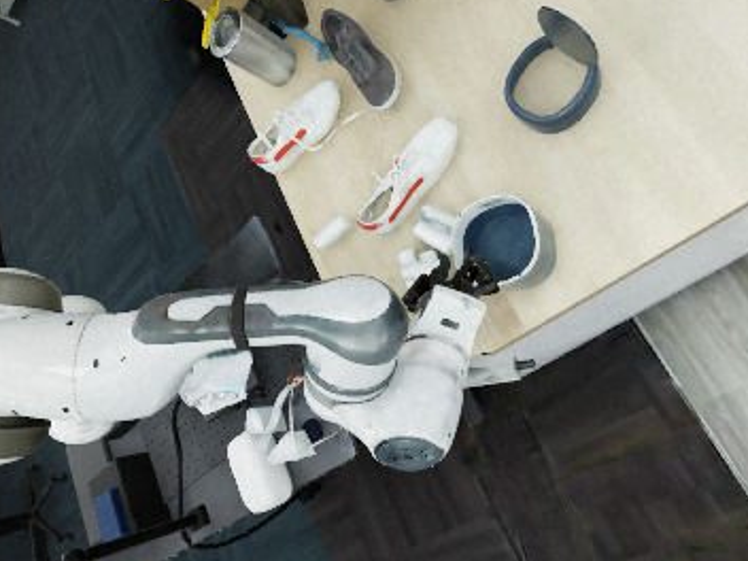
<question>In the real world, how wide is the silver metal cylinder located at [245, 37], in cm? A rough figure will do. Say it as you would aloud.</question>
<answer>Nine centimetres</answer>
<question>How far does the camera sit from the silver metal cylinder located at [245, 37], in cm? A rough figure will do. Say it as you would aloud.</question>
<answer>One hundred centimetres</answer>
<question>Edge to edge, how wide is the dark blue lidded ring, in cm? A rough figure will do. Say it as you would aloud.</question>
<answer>Fourteen centimetres</answer>
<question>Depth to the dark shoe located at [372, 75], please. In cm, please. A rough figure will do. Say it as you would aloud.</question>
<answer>Ninety-six centimetres</answer>
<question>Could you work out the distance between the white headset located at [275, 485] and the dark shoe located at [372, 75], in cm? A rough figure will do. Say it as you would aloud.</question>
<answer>Eighty-three centimetres</answer>
